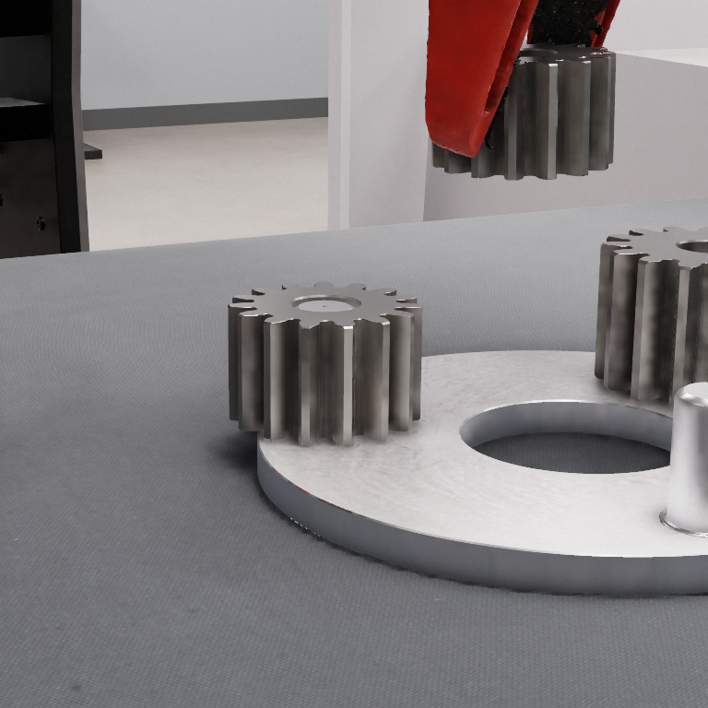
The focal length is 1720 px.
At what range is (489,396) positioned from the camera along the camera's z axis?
0.395m

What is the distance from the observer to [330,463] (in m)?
0.348

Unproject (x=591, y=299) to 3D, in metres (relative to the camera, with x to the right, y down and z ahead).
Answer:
(0.072, -0.017, 0.524)

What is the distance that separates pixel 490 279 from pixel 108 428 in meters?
0.187

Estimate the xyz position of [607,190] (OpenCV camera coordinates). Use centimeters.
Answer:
(32.3, -20.9, 219.0)

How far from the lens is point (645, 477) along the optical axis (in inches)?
13.48

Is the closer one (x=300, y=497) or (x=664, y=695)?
(x=664, y=695)

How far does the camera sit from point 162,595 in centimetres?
30.3

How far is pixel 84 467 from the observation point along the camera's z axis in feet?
1.208

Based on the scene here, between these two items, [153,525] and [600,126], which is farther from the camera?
[600,126]

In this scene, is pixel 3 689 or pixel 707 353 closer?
pixel 3 689

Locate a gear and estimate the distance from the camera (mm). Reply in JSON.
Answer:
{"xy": [343, 387], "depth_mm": 355}

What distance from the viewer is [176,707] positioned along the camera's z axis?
0.262 metres

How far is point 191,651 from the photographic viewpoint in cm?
28.1

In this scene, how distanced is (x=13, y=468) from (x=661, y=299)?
148 millimetres

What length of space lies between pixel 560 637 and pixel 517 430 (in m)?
0.109

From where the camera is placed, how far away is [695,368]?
15.28 inches

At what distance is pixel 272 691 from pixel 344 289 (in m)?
0.134
